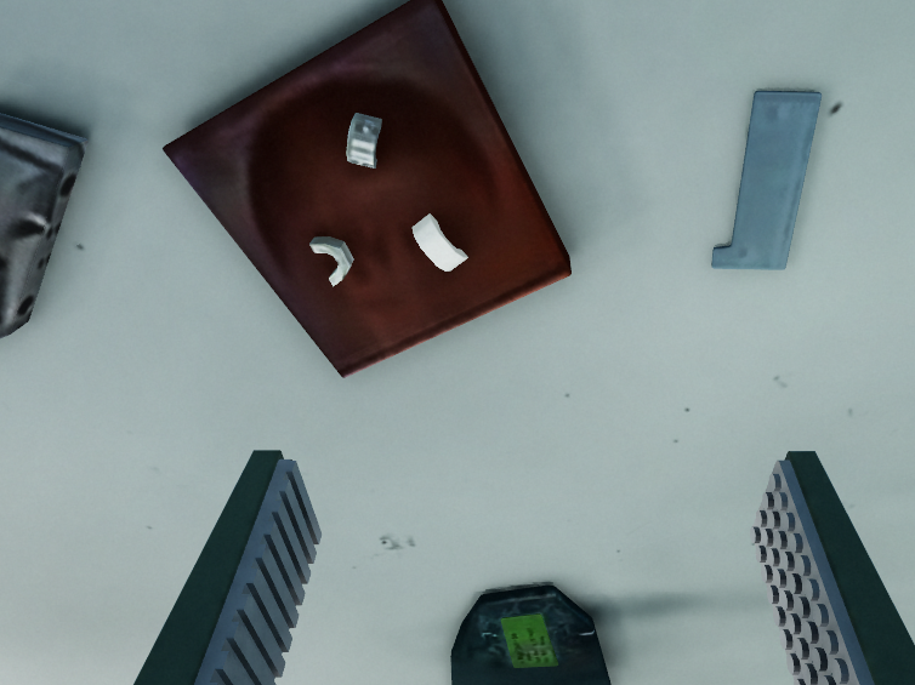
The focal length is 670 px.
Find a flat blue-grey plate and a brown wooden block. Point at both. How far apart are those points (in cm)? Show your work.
Flat blue-grey plate: pixel (759, 190), depth ≈ 24.3 cm
Brown wooden block: pixel (465, 157), depth ≈ 22.2 cm
Difference across the image ≈ 10.5 cm
Depth difference = 24.3 - 22.2 = 2.1 cm
Total distance = sqrt(difference across the image^2 + depth difference^2) = sqrt(10.5^2 + 2.1^2) = 10.7 cm
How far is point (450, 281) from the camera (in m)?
0.246
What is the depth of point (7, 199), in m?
0.233
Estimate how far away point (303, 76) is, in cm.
21.0
